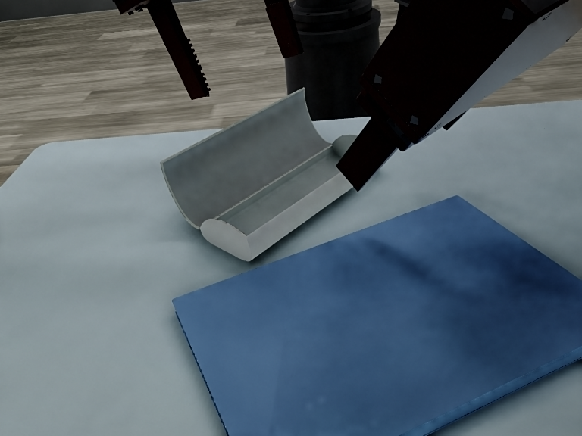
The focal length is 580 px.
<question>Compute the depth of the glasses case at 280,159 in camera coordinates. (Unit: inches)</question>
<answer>roughly 18.7 inches</answer>
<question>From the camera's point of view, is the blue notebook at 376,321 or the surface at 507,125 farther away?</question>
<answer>the surface at 507,125</answer>
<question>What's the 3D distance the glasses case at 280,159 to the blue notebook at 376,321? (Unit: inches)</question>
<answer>roughly 7.8 inches</answer>
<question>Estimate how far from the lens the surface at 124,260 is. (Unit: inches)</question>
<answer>roughly 16.1 inches</answer>
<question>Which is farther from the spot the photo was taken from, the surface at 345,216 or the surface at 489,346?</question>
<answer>the surface at 345,216</answer>
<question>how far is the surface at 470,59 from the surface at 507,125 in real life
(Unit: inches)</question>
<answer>roughly 11.9 inches</answer>
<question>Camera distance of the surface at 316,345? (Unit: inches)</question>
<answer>roughly 12.1 inches</answer>
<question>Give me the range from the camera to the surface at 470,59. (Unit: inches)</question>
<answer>roughly 9.3 inches</answer>
